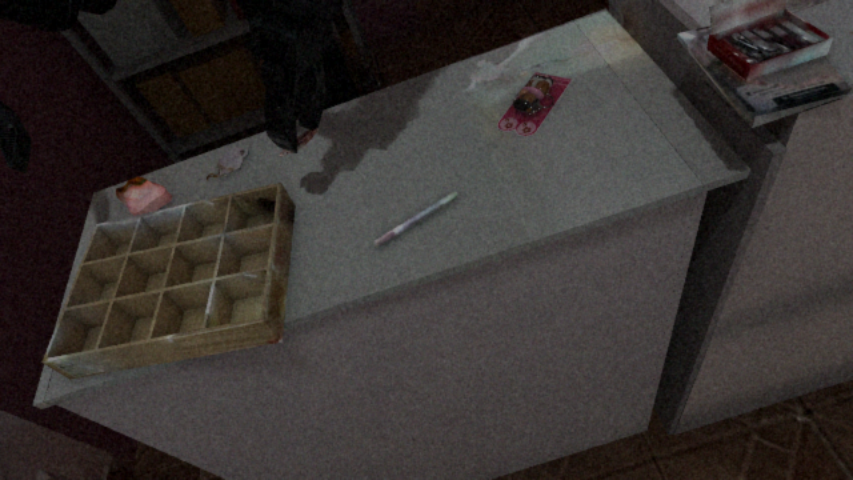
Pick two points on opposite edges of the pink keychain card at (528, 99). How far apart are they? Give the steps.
Actual size: about 5.3 cm
Edge pixels: (518, 92), (548, 113)
Size in pixels = sqrt((548 - 518)^2 + (113 - 92)^2) = 37 px
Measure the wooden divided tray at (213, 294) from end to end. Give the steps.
Actual size: about 30.7 cm
Edge pixels: (66, 300), (290, 260)
Size in pixels = sqrt((290 - 66)^2 + (300 - 260)^2) = 228 px
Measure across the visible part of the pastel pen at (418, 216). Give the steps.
Actual size: about 12.4 cm
Edge pixels: (376, 243), (457, 193)
Size in pixels = sqrt((457 - 376)^2 + (243 - 193)^2) = 95 px
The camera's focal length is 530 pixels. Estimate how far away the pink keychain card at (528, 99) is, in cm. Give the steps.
Distance = focal length * actual size / size in pixels = 530 * 5.3 / 37 = 75.9 cm
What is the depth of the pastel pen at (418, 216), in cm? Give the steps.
Distance = focal length * actual size / size in pixels = 530 * 12.4 / 95 = 69.2 cm
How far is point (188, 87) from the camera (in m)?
2.349
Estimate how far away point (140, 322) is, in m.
0.708
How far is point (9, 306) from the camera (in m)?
1.441
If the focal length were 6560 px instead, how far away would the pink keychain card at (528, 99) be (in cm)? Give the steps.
Distance = focal length * actual size / size in pixels = 6560 * 5.3 / 37 = 939.7 cm
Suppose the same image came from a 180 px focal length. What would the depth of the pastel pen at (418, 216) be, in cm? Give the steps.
Distance = focal length * actual size / size in pixels = 180 * 12.4 / 95 = 23.5 cm
